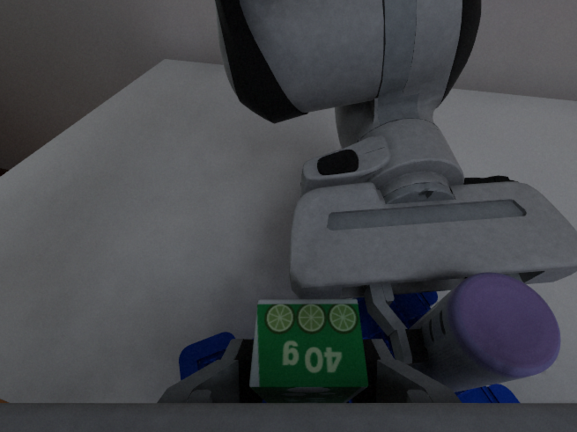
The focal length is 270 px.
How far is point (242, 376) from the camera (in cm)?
9.8
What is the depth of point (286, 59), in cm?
17.6
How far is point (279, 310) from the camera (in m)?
0.091
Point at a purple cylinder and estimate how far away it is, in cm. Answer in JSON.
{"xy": [468, 346], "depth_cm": 12.1}
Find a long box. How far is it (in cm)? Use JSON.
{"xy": [329, 366], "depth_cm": 8.1}
